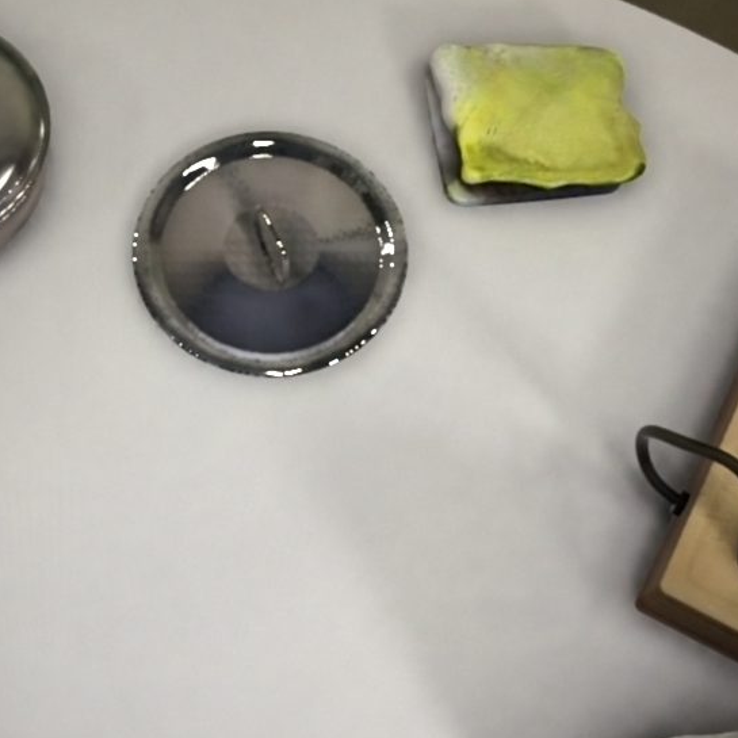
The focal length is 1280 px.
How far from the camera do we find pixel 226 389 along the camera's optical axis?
0.445 metres

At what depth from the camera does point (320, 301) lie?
458 mm

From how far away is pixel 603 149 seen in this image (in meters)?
0.469

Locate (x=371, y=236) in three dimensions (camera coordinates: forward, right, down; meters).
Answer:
(0.471, 0.001, -0.049)

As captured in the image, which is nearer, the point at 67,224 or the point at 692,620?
the point at 692,620

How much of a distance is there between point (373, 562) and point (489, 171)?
14.9 centimetres

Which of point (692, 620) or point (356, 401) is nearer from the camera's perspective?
point (692, 620)

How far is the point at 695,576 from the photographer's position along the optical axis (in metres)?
0.404

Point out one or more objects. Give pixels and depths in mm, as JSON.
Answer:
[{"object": "steel lid", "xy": [259, 232], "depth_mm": 464}, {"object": "small steel pan", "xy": [0, 232], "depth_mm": 444}, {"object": "yellow sponge", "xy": [528, 130], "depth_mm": 471}]

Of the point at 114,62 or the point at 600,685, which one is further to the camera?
the point at 114,62

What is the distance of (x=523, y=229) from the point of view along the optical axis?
0.478 m

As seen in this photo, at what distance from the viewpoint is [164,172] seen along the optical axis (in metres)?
0.475

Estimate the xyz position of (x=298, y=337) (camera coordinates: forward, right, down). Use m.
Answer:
(0.453, -0.025, -0.011)

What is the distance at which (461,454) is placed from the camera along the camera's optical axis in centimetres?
44.3

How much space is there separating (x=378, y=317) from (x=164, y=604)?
0.125 m

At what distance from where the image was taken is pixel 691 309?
1.548ft

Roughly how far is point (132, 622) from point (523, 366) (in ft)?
0.534

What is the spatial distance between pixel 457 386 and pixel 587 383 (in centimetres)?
4.7
